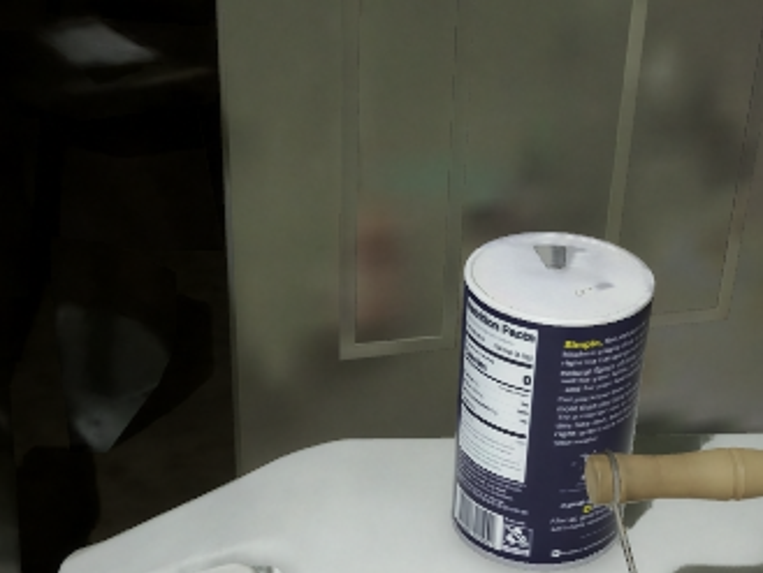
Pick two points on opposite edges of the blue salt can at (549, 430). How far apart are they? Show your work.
True size ≈ 15.9 cm
Endpoints: (542, 570), (561, 232)
Size in pixels = sqrt((561 - 542)^2 + (570 - 232)^2) = 339 px
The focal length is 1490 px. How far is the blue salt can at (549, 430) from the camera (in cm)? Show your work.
Depth = focal length * true size / size in pixels = 1490 * 15.9 / 339 = 69.9 cm
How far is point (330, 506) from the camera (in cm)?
74.1
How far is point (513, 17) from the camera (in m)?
1.66
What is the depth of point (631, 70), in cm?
174.5
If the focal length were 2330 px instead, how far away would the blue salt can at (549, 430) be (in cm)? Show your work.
Depth = focal length * true size / size in pixels = 2330 * 15.9 / 339 = 109.3 cm
